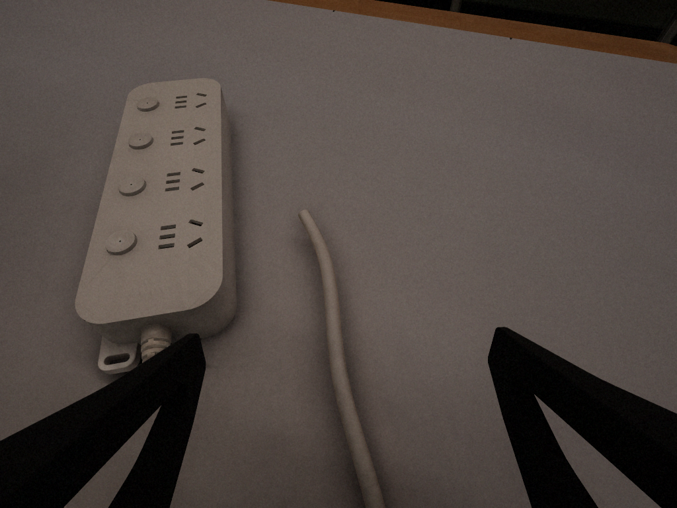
Input: Please tell me the depth of the white power strip at [147, 215] as seen from the camera.
A. 20.0 cm
B. 35.9 cm
C. 11.2 cm
Output: A
Input: Please tell me the depth of point [454, 302] as seen from the camera.
A. 42.1 cm
B. 4.8 cm
C. 9.9 cm
D. 20.5 cm
Output: D
Input: Please tell me the depth of point [454, 384] as seen from the camera.
A. 35.7 cm
B. 17.8 cm
Output: B
Input: Please tell me the depth of point [237, 237] as seen from the camera.
A. 6.7 cm
B. 23.1 cm
C. 15.3 cm
D. 10.1 cm
Output: B
